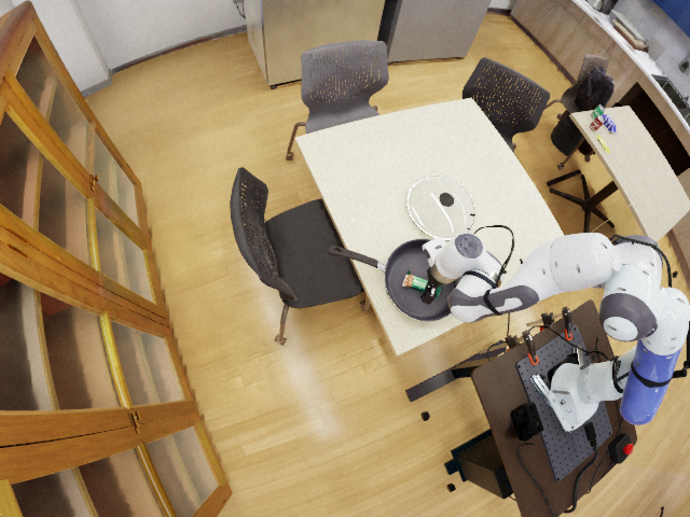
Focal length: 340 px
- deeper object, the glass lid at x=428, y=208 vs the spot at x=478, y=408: the spot at x=478, y=408
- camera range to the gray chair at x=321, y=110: 1.65 m
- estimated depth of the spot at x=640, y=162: 1.56 m
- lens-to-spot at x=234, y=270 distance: 1.79 m
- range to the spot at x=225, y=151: 2.03 m
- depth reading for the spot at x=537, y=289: 0.59 m
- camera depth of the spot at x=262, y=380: 1.61 m
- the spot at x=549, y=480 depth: 0.79 m
